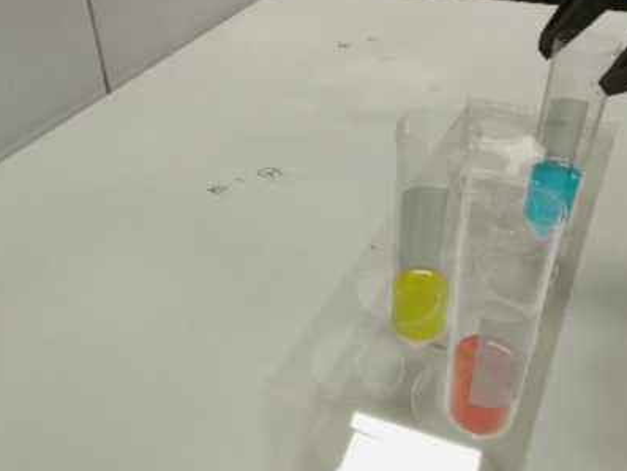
Query: Give the 3D distance separating the test tube located at (564, 109) and the spot at (146, 155).
Result: 29.4 centimetres
Query: Which is closest to the camera between the spot at (116, 27) and the test tube located at (564, 109)?
Result: the test tube located at (564, 109)
Query: The spot at (146, 155) is how far from the camera?
Result: 46.2 centimetres
Query: How far off is the spot at (315, 204) from whoever took this picture?
Result: 40.6 centimetres
Query: How far away does the spot at (439, 70) sit from the point where this was shot?
Result: 58.1 centimetres
Query: Please report the distance between the lens and the spot at (32, 57).
Result: 47.0 centimetres
Query: Distance, the spot at (439, 70) to the spot at (245, 229)?
Result: 29.4 centimetres
Query: Checking: how far is the spot at (245, 229) from my camera right now?
Result: 38.5 centimetres
